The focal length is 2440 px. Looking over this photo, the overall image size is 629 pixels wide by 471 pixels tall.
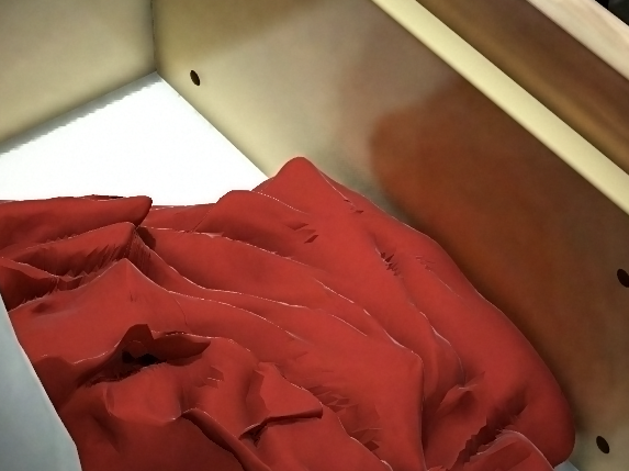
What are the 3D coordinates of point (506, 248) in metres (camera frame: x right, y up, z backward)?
(0.068, -0.005, -0.860)

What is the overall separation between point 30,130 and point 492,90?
0.263m

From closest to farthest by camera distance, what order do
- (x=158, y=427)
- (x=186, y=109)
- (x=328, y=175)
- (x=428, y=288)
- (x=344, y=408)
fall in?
(x=158, y=427)
(x=344, y=408)
(x=428, y=288)
(x=328, y=175)
(x=186, y=109)

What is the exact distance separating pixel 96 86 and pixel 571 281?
0.910 feet

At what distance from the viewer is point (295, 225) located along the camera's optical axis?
880mm

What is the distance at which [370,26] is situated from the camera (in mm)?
872

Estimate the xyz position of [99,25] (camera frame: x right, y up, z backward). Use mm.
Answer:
(-89, 87, -1009)

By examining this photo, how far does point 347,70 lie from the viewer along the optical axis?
901mm

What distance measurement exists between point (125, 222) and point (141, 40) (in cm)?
22.8

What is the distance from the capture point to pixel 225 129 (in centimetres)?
101.2

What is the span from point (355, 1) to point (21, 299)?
0.564ft

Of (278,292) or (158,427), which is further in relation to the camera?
(278,292)

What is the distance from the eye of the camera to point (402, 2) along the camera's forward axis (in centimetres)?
86.0

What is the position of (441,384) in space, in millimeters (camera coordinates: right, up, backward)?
(43, -51, -826)

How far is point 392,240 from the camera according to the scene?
2.927ft

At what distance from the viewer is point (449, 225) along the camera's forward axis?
88.7 cm

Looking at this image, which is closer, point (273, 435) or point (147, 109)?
point (273, 435)

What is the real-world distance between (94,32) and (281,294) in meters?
0.207

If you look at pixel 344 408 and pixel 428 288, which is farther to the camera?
pixel 428 288

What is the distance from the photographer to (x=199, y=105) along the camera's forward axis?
1.023 m

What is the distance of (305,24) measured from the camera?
2.995 ft

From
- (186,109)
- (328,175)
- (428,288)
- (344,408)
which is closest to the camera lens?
(344,408)

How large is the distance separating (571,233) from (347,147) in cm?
13.5
